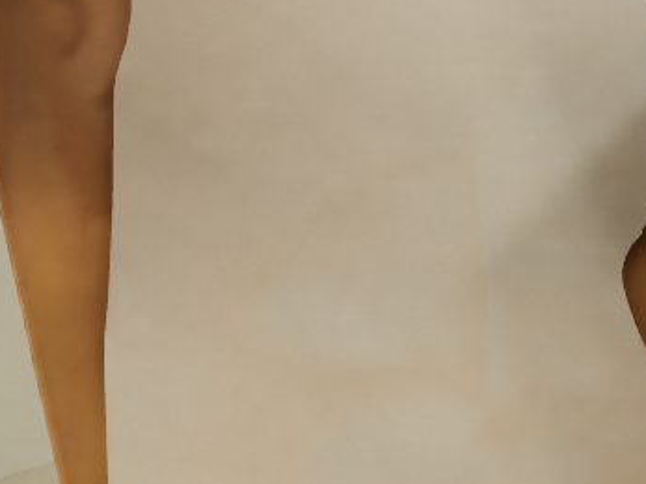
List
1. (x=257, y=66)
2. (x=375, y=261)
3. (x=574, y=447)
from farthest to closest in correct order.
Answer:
(x=257, y=66), (x=375, y=261), (x=574, y=447)

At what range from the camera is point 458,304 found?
1.283 meters

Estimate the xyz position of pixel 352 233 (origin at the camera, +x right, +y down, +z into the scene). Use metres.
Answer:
(0.008, -0.002, 1.320)

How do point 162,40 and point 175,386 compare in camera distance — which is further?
point 162,40

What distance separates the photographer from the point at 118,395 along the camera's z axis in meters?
1.289

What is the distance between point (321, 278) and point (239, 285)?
23 millimetres

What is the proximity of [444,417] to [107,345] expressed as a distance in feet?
0.363

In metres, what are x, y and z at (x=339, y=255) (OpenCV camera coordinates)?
(0.005, 0.004, 1.314)

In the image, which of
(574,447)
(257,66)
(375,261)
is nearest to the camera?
(574,447)

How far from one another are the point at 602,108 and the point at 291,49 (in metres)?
0.108

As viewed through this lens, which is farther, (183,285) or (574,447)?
(183,285)

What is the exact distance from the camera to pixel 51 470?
8.373 feet

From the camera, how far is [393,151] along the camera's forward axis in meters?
1.346

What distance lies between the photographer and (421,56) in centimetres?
137.9

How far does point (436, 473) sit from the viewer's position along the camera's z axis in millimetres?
1229

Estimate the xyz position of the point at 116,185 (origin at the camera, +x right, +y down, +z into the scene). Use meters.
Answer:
(-0.058, -0.016, 1.367)

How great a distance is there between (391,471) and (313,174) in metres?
0.138

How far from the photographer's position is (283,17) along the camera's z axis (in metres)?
1.413

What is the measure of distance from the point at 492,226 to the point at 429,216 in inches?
0.80

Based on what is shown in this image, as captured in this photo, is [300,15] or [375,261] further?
[300,15]

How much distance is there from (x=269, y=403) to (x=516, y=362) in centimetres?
6.7

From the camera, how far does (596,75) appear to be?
4.430 ft

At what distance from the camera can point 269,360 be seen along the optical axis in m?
1.285
